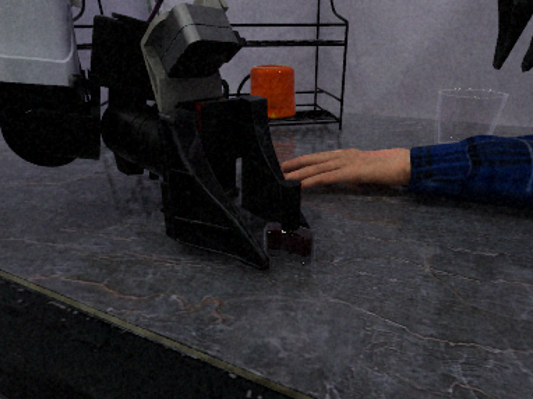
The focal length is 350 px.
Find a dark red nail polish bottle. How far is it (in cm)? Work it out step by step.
Pixel: (299, 240)
Edge pixels: (263, 241), (315, 247)
Span in pixels = √((315 - 263)² + (247 - 241)²) = 52 px
Actual span ≈ 4.0 cm
Depth = focal length × actual span / span in pixels = 350 × 4.0 / 52 = 26.9 cm
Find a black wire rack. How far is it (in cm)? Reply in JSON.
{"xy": [313, 116], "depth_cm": 67.0}
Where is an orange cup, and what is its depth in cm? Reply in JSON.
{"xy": [269, 78], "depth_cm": 61.5}
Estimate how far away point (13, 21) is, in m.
0.24
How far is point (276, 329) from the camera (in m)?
0.21
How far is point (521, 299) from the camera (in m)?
0.23
